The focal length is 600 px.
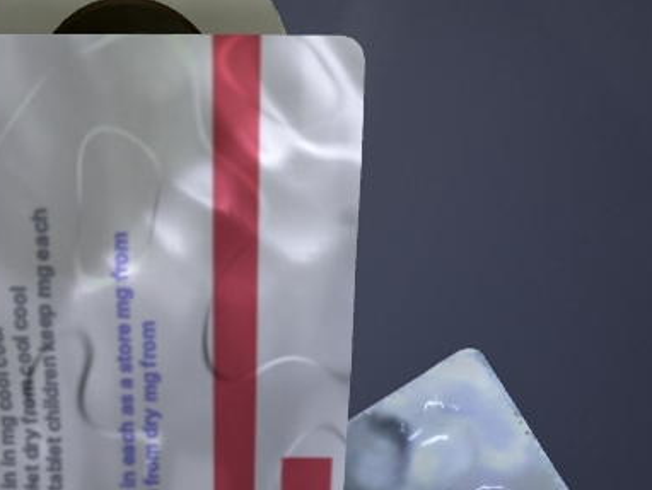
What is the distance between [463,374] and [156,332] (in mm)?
54

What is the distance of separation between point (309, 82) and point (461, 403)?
59 mm

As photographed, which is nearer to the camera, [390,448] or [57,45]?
[57,45]

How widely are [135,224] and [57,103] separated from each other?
0.057ft

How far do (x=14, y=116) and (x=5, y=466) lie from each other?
4.7 centimetres

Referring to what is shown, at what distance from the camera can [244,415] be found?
3.13 inches

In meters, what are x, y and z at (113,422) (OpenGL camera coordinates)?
(-0.029, -0.024, -0.077)

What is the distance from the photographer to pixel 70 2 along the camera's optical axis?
0.077 meters

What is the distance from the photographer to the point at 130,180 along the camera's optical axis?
75 mm

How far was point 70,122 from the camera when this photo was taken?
74 millimetres

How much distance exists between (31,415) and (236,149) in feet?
0.150

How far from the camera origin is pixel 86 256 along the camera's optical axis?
75 mm

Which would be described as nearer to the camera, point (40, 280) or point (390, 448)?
point (40, 280)

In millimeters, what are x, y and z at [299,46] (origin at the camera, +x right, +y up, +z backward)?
(-4, 24, -78)

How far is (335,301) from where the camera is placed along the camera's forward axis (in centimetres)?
8.1

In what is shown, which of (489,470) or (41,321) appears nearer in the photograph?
(41,321)

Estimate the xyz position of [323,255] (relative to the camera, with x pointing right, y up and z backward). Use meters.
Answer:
(-0.001, -0.002, -0.080)

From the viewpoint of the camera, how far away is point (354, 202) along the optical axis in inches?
3.15

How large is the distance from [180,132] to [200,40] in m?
0.011

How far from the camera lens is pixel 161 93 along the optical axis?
0.075 m

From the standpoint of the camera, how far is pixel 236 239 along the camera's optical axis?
78 millimetres
